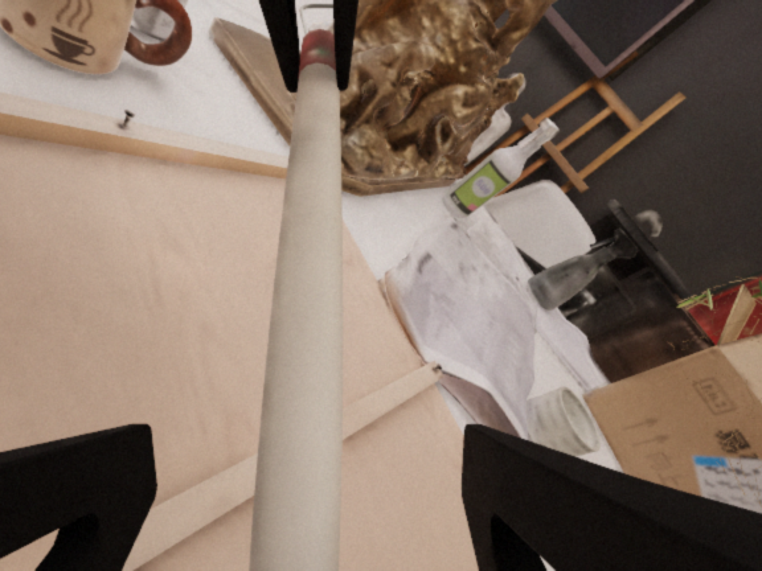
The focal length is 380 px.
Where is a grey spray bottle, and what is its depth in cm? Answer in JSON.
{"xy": [548, 286], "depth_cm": 79.0}
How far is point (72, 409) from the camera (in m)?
0.195
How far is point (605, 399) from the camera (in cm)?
66.7
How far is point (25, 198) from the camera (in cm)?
23.6
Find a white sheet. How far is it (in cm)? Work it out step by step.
Location: (577, 350)
Opposite edges: (537, 304), (602, 383)
Size in the image = √((602 - 537)² + (383 - 304)²) = 102 px
Real size ≈ 21.9 cm
Depth = focal length × real size / size in the image = 380 × 21.9 / 102 = 81.6 cm
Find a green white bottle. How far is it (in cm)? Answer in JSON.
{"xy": [480, 190], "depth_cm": 71.3}
